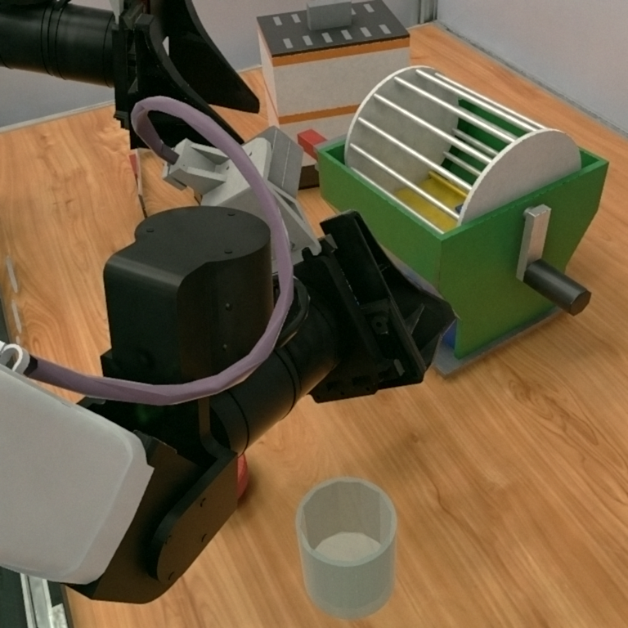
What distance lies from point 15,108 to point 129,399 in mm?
899

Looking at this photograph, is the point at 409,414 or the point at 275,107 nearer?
the point at 409,414

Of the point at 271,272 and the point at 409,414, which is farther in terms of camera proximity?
the point at 409,414

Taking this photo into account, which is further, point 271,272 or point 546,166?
point 546,166

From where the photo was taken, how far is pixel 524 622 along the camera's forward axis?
1.433ft

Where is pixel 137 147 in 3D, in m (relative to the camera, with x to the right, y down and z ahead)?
(-0.138, -0.130, 0.560)

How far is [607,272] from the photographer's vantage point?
0.672m

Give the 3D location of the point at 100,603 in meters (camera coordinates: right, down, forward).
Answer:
(-0.138, 0.187, 0.464)

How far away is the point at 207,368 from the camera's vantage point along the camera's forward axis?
0.303 meters

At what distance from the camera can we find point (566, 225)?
22.27 inches

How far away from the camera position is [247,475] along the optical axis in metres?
0.510

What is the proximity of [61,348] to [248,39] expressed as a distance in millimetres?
654

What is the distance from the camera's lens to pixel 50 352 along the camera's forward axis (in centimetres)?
64.1

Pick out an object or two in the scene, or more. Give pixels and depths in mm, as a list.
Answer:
- clear cylindrical container (349,571): 405 mm
- white box (319,85): 728 mm

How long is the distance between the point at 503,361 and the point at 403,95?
0.236 meters

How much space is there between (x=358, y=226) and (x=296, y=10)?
827 millimetres

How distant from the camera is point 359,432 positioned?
1.814 ft

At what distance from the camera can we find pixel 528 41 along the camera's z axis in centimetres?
99.4
